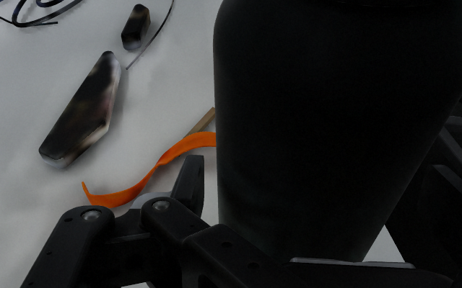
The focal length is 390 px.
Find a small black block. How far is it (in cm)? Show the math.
Position in the image: (139, 19)
Edge pixels: (126, 23), (146, 33)
Apparent size = √((146 − 126)² + (33 − 23)²) = 22 px
Actual size ≈ 2.5 cm
Distance from the camera = focal length × actual size ÷ apparent size = 390 × 2.5 ÷ 22 = 44.3 cm
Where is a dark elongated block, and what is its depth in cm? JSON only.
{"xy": [75, 133], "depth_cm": 33.3}
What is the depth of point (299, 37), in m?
0.089
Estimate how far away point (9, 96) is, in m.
0.385
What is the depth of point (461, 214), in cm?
12.5
